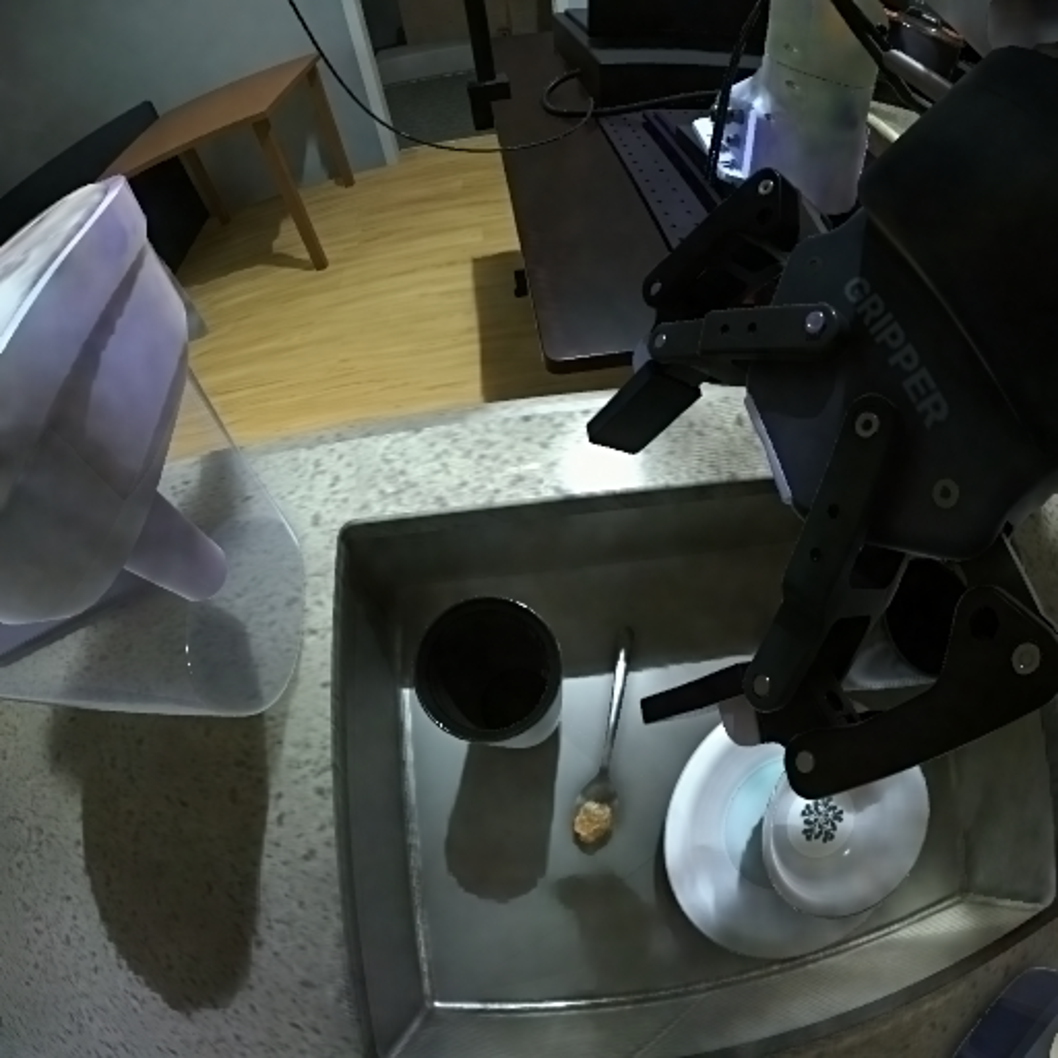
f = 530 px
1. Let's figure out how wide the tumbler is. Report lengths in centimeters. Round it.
roughly 8 cm
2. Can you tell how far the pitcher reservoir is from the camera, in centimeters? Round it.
roughly 11 cm
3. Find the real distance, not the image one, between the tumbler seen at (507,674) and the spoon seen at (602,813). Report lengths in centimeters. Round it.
roughly 14 cm
